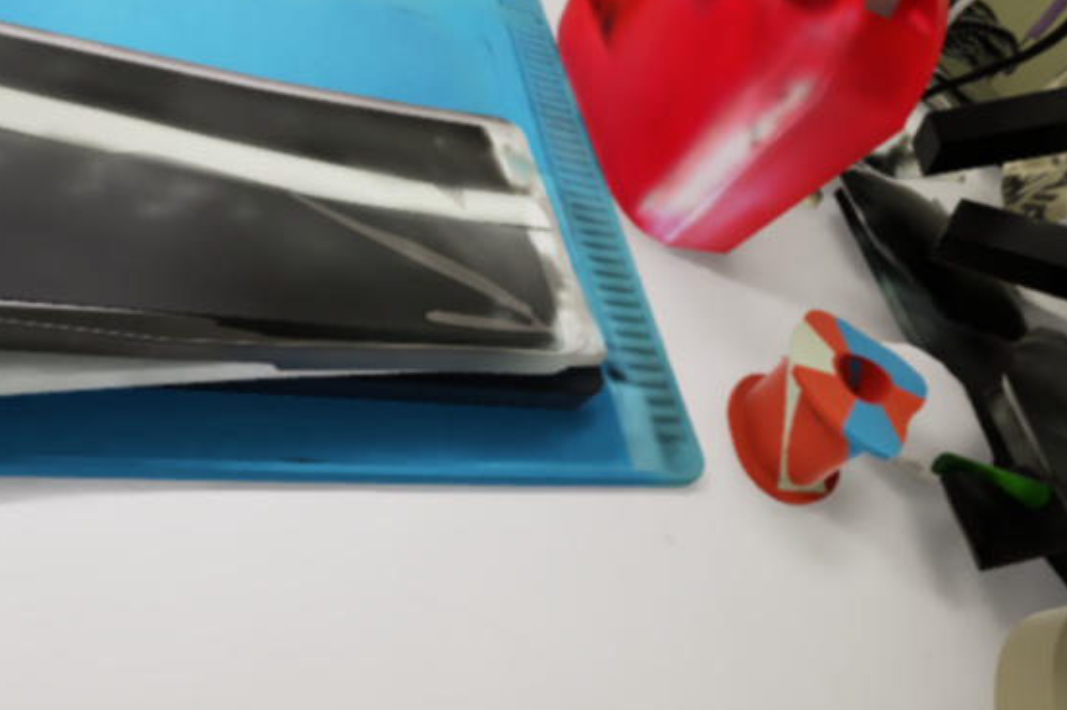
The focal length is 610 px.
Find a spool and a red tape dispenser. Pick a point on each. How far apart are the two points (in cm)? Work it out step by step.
Spool: pixel (815, 404), depth ≈ 16.1 cm
Red tape dispenser: pixel (662, 26), depth ≈ 20.7 cm
Gap across the image ≈ 13.2 cm
Depth gap = 20.7 - 16.1 = 4.6 cm
Total distance = sqrt(gap across the image^2 + depth gap^2) = sqrt(13.2^2 + 4.6^2) = 14.0 cm
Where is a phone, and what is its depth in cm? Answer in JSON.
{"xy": [203, 178], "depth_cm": 13.2}
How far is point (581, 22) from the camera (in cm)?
25.5
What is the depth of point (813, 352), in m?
0.17
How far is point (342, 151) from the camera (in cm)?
15.3
